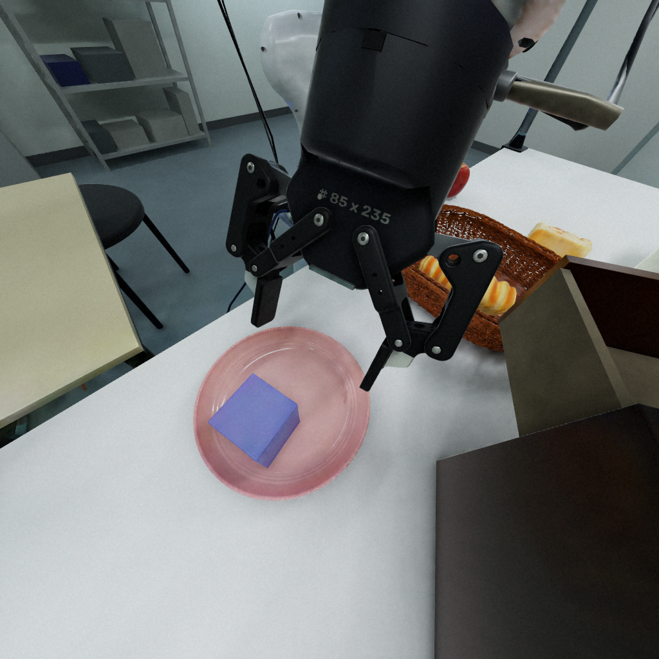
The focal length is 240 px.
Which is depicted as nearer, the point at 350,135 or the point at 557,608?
the point at 350,135

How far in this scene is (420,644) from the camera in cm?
19.5

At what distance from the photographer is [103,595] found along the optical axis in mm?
200

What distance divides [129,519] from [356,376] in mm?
268

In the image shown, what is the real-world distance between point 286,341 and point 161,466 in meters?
0.194

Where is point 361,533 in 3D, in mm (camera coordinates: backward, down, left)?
(-232, 199, -31)

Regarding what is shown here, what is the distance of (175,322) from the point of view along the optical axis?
4.158 feet

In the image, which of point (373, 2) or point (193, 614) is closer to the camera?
point (373, 2)

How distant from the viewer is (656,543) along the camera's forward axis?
8.7cm

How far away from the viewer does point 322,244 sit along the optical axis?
131 millimetres

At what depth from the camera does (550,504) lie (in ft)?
0.424

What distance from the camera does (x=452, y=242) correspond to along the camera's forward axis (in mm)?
110

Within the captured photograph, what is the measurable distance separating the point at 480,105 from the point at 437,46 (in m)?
0.026

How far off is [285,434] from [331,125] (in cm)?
25.1

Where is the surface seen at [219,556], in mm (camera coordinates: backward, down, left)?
(-218, 207, 100)

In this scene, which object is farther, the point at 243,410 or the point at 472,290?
the point at 243,410

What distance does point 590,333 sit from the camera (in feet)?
0.473
